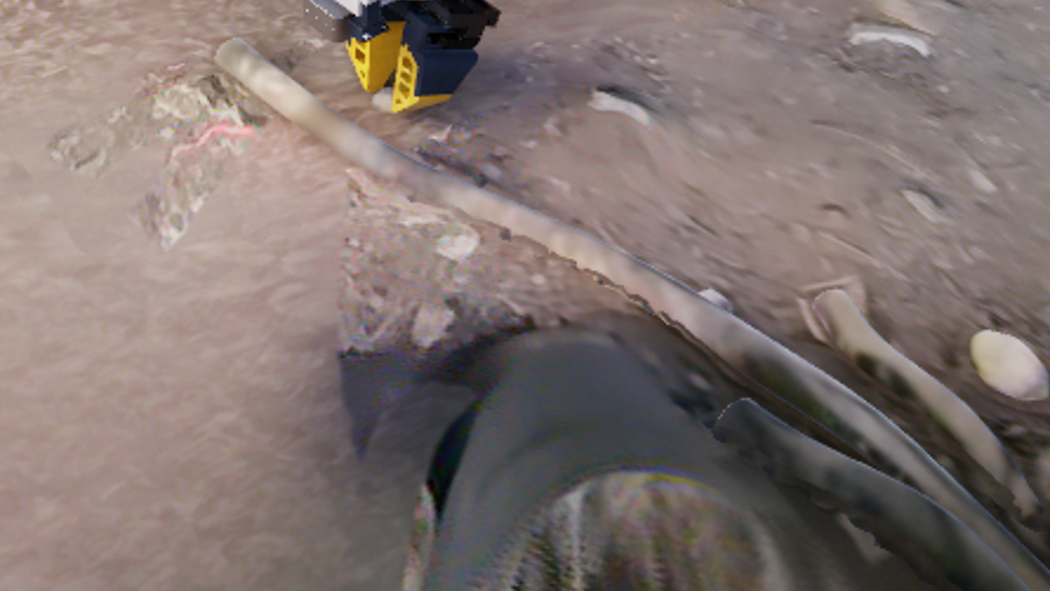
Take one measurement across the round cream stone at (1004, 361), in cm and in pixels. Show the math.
True size ≈ 5.8 cm
Edge pixels: (977, 334), (1042, 400)
Size in pixels = sqrt((1042 - 977)^2 + (400 - 334)^2) = 93 px
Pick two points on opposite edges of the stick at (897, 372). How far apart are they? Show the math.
True size ≈ 20.0 cm
Edge pixels: (816, 297), (1045, 509)
Size in pixels = sqrt((1045 - 816)^2 + (509 - 297)^2) = 312 px
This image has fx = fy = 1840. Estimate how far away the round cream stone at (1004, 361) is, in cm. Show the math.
Distance = focal length * true size / size in pixels = 1840 * 5.8 / 93 = 114.8 cm
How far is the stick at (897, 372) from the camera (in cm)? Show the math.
Distance = focal length * true size / size in pixels = 1840 * 20.0 / 312 = 117.9 cm
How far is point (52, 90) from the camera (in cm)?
135.3
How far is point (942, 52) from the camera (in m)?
1.42
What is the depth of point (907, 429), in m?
1.10
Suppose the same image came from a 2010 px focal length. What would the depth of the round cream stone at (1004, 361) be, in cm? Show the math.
Distance = focal length * true size / size in pixels = 2010 * 5.8 / 93 = 125.4 cm
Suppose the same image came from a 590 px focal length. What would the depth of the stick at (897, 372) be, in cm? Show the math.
Distance = focal length * true size / size in pixels = 590 * 20.0 / 312 = 37.8 cm
